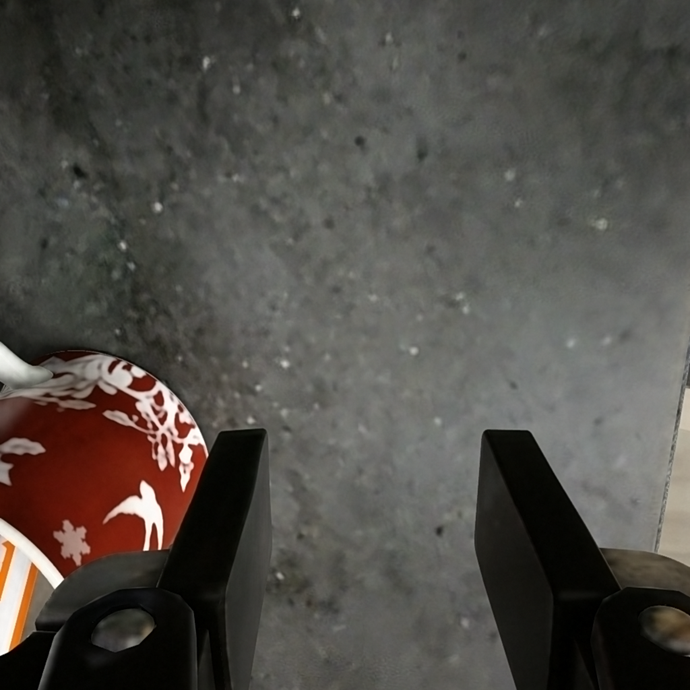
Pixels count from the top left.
**I need to line up with the spot at x=28, y=225. How far sideways (metres)?**
0.118 m left

**Compute the left/right, up/down and forward/back components of the move to the spot at x=61, y=91, in the hand frame. Measure in metres.**
0.098 m left, 0.058 m up, 0.144 m forward

**How far is the spot at x=455, y=574 laterally from where the fingertips are (metres)?**
0.039 m right

